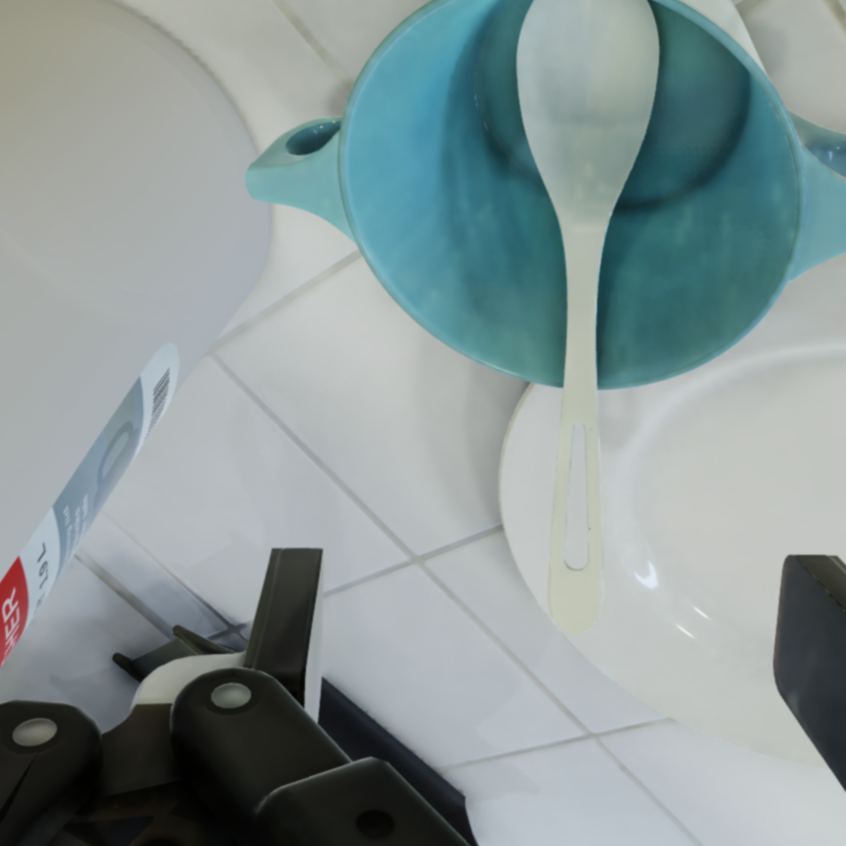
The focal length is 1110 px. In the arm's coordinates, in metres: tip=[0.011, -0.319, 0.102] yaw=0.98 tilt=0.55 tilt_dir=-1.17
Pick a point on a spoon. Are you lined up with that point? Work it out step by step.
Spoon: pixel (570, 30)
Spot straight below the gripper: (666, 148)
Offset right in the image ~ -0.027 m
Offset up in the image ~ 0.028 m
Image right, in the arm's axes = (cos(yaw), sin(yaw)) = (cos(0.98), sin(0.98)) = (0.557, 0.830)
Image up, in the arm's axes = (-sin(yaw), cos(yaw)) = (-0.830, 0.557)
Move = offset right * image right + offset up * image up = -0.027 * (0.557, 0.830) + 0.028 * (-0.830, 0.557) = (-0.038, -0.007) m
Goal = tip + move = (0.011, -0.319) + (-0.038, -0.007) = (-0.027, -0.326) m
Length of the move = sqrt((-0.038)**2 + (-0.007)**2) = 0.039 m
Lined up (within 0.02 m)? 0.039 >= 0.02, so no
